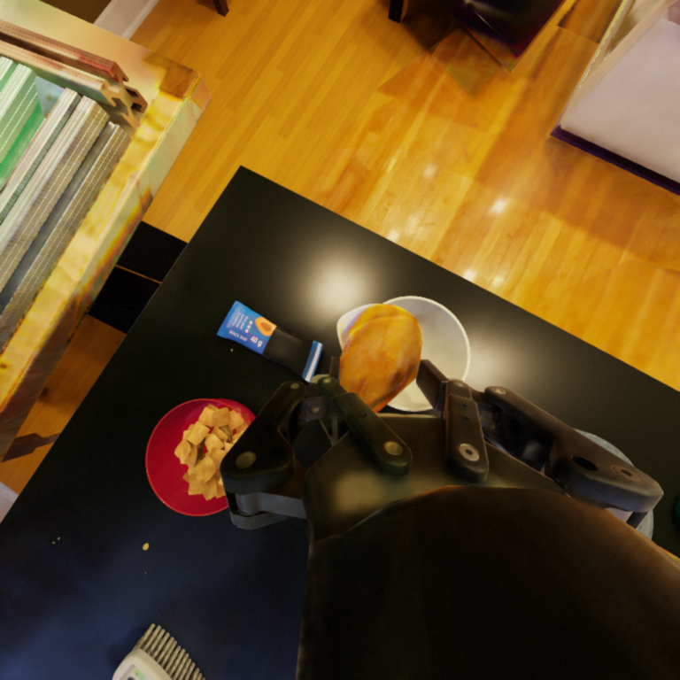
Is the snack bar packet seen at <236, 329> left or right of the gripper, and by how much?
That's 16.5 cm to the left.
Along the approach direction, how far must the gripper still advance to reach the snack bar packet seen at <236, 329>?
Looks like 9.1 cm.
